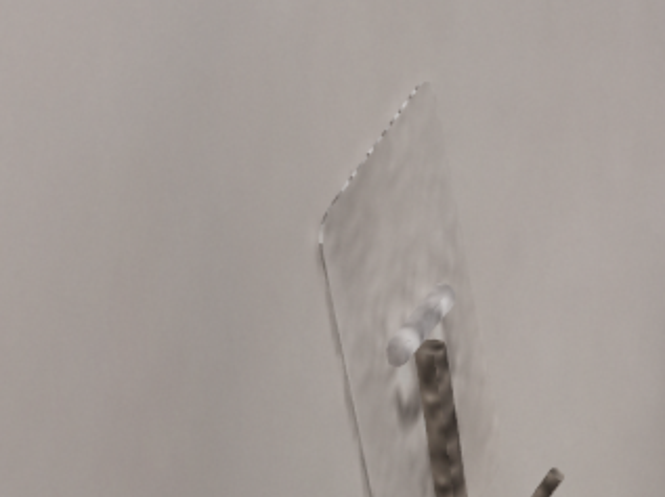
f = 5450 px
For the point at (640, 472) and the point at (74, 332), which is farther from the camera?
Between the point at (640, 472) and the point at (74, 332), the object deeper in the scene is the point at (640, 472).

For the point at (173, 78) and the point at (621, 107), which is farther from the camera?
Between the point at (173, 78) and the point at (621, 107), the object deeper in the scene is the point at (621, 107).

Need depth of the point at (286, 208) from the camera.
From the viewpoint of this photo, the point at (286, 208) is 64.5cm away.

